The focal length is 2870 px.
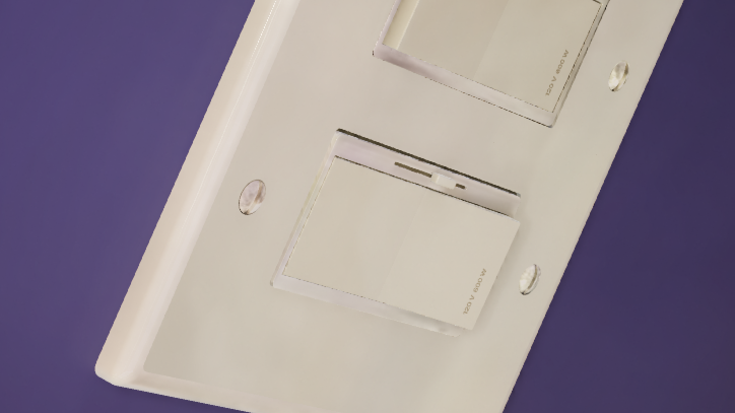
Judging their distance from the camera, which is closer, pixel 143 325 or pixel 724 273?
pixel 143 325

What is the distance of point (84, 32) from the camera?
0.475 metres

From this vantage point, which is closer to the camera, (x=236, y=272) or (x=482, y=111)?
(x=236, y=272)

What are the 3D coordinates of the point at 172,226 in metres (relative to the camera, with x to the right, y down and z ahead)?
(-0.034, 0.004, 0.506)

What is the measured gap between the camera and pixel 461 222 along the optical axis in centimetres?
56.3

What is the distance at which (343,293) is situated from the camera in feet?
1.790

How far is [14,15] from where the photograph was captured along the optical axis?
46.2 cm

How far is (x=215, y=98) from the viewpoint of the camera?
50.6cm

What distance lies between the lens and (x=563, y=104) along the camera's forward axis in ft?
1.898

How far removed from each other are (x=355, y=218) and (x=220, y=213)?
3.8cm

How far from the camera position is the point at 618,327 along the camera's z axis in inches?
25.18

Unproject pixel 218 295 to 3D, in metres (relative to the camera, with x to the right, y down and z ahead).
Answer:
(-0.027, 0.016, 0.518)

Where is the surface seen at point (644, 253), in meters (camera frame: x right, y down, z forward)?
(0.061, 0.010, 0.635)

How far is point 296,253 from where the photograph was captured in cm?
53.0

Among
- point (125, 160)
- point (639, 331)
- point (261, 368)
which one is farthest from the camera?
point (639, 331)

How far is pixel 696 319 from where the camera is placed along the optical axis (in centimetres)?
66.4

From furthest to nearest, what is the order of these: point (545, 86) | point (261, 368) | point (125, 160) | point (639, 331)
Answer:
point (639, 331), point (545, 86), point (261, 368), point (125, 160)

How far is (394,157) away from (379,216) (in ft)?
0.039

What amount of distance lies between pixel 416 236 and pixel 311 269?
2.9cm

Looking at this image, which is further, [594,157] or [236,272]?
[594,157]

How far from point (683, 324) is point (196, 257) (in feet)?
0.603

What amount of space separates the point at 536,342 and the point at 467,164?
2.71 inches

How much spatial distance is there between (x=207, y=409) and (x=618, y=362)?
0.137m
